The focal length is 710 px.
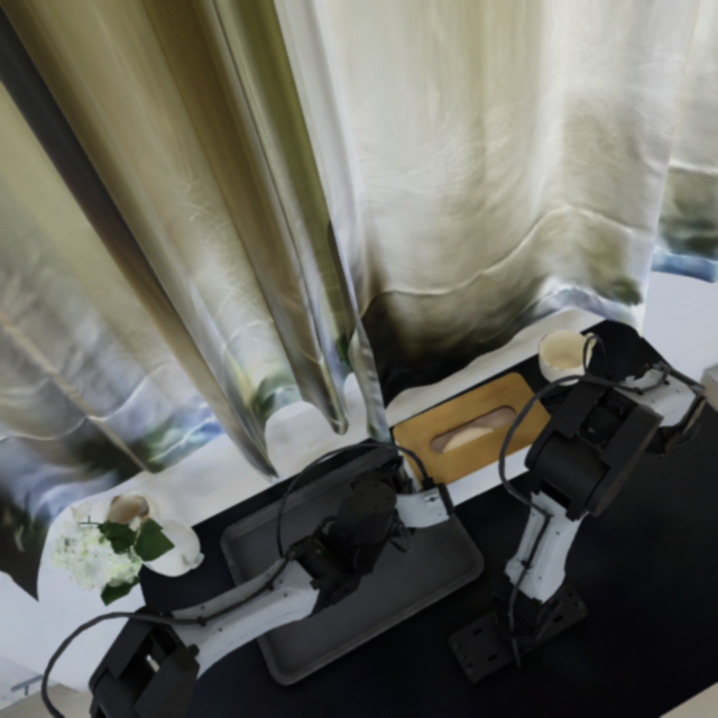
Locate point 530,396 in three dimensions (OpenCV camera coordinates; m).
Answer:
(0.261, 0.057, 1.083)

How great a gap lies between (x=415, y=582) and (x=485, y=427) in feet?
0.878

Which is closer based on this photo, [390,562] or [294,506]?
[390,562]

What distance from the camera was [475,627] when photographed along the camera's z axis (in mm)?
1034

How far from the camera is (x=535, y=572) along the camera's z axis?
0.872 meters

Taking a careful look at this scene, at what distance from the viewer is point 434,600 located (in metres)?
1.075

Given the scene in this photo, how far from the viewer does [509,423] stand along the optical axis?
1.062 m

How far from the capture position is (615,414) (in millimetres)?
766

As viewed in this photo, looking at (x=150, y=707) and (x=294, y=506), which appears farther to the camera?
(x=294, y=506)

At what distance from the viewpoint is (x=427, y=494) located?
3.103ft

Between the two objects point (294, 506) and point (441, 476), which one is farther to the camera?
point (294, 506)

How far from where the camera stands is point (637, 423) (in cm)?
72.8

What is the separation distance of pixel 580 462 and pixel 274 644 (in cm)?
60.1

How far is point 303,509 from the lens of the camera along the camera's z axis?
1218mm

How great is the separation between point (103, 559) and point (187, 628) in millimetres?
229

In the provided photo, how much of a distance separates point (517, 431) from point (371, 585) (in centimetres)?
33.7

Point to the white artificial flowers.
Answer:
(100, 565)

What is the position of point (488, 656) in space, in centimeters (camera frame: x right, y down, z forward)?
(18.4, 42.3, 100.8)
